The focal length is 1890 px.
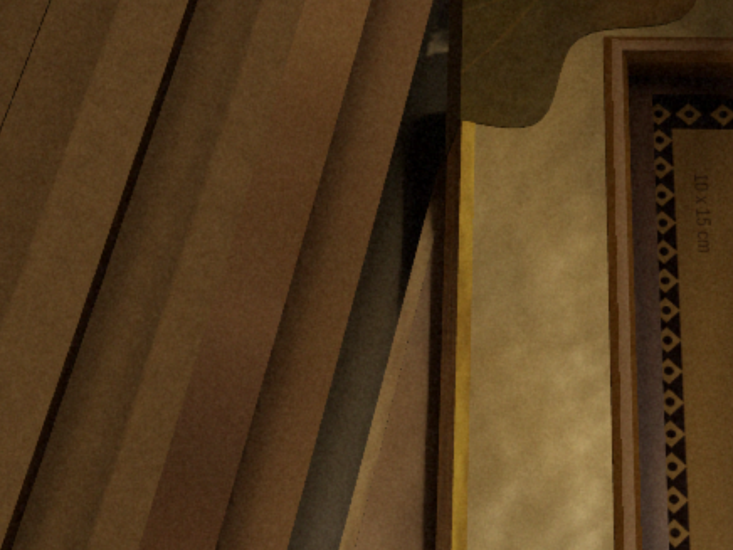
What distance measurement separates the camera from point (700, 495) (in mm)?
366

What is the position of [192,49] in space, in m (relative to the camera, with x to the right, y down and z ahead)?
(-0.025, -0.032, 0.274)

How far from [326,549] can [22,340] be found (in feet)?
0.635

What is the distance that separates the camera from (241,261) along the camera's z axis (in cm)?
14.0

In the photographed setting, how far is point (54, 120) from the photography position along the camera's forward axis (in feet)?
0.842

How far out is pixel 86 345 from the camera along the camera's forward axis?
9.83 inches

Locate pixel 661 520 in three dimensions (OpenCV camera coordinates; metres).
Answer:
(0.057, 0.047, 0.362)

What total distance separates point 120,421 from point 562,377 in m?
0.145

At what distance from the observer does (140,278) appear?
0.838ft

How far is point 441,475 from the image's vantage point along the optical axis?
0.377 meters

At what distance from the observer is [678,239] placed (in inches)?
15.64

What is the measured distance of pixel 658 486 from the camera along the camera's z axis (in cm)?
36.5

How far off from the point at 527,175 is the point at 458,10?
5.1cm

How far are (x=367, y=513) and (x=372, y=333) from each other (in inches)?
2.75

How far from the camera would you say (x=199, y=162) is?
266 mm

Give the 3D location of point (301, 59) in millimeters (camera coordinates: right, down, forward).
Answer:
(-5, -17, 149)
